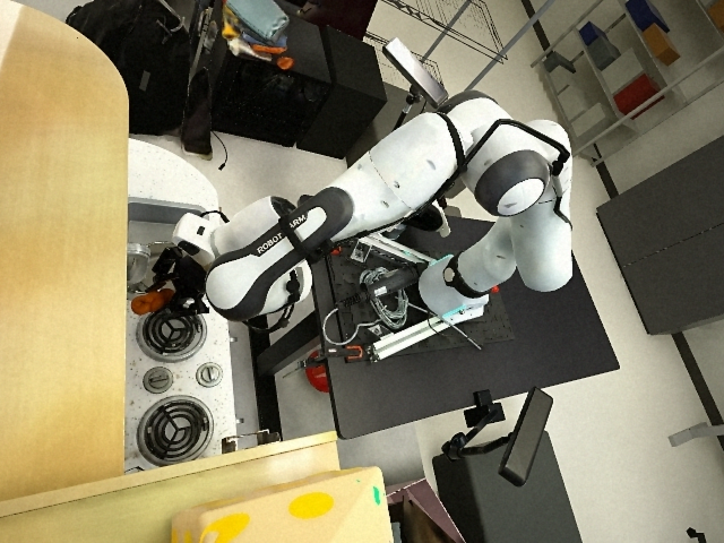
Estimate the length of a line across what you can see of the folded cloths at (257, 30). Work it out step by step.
Real span ≈ 22.5 cm
Endpoints: (221, 30), (283, 30)
Span in the image = 283 - 221 = 62 px
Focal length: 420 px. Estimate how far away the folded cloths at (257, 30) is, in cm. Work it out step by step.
Distance = focal length · real span / span in the image = 420 · 22.5 / 62 = 152.4 cm
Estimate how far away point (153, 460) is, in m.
0.772
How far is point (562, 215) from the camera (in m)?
0.732
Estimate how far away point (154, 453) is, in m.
0.782
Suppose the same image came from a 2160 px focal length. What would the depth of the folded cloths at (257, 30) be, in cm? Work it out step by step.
Distance = focal length · real span / span in the image = 2160 · 22.5 / 62 = 783.9 cm
